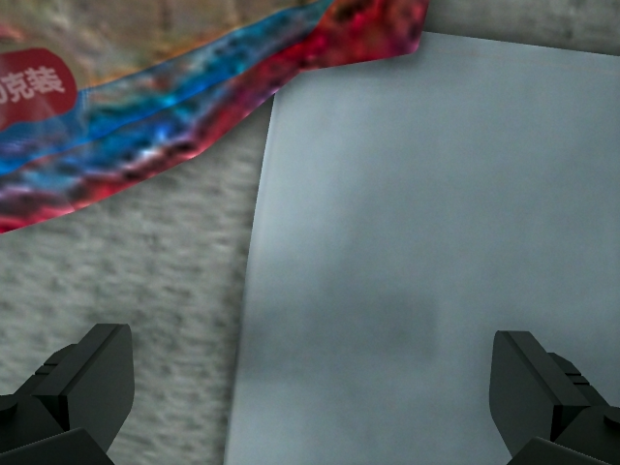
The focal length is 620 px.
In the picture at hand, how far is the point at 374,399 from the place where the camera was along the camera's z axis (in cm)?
17.2

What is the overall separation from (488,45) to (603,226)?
55 millimetres

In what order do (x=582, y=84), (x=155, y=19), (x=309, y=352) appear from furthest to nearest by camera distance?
(x=309, y=352), (x=582, y=84), (x=155, y=19)

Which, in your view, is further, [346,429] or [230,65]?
[346,429]

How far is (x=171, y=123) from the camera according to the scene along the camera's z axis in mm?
133

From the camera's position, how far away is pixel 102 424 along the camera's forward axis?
5.01 inches

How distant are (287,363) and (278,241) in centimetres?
3.5

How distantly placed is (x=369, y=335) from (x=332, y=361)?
1.3cm

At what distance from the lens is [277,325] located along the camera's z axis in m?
0.167

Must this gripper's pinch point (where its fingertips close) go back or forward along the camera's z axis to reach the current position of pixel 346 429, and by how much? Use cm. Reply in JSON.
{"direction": "forward", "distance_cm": 2.2}

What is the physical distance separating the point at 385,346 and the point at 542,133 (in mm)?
68

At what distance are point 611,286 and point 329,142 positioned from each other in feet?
0.272

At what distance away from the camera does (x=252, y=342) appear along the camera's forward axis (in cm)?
16.8

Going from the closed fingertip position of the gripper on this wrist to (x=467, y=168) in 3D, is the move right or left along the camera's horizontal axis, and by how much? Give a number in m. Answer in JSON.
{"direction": "right", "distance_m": 0.039}

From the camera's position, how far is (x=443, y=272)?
162 mm

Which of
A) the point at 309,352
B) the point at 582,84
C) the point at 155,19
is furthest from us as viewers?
the point at 309,352

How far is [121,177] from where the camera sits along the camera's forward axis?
0.437 ft

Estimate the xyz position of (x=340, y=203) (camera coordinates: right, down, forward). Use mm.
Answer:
(8, -7, 160)

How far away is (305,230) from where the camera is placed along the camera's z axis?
16.1 centimetres

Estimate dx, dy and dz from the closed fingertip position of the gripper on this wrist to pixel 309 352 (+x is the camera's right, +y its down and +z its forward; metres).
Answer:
(-0.001, 0.003, 0.017)

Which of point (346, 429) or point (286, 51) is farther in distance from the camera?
point (346, 429)

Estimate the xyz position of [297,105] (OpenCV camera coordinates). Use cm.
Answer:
(-0.3, -3.2, 15.4)

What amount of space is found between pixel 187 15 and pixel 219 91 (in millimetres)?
18

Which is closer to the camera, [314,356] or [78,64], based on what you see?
[78,64]

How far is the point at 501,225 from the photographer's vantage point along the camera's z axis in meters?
0.159

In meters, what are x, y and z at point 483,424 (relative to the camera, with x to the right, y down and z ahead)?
(0.048, 0.054, 0.173)

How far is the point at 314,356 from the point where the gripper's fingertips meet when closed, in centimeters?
1.8
